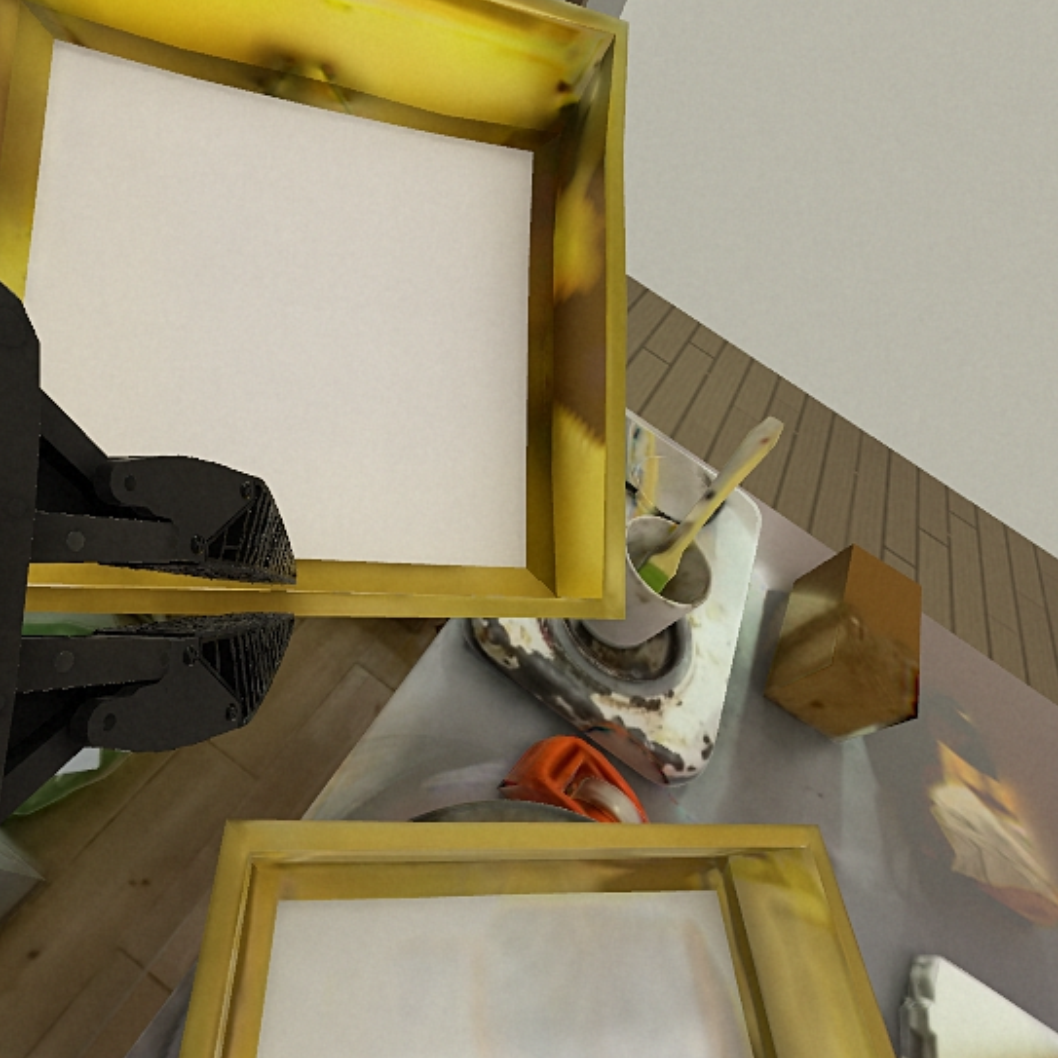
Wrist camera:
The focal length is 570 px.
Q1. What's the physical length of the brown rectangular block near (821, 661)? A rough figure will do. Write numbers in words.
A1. Nineteen centimetres

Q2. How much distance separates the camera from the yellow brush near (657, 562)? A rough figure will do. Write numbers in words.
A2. Forty-five centimetres

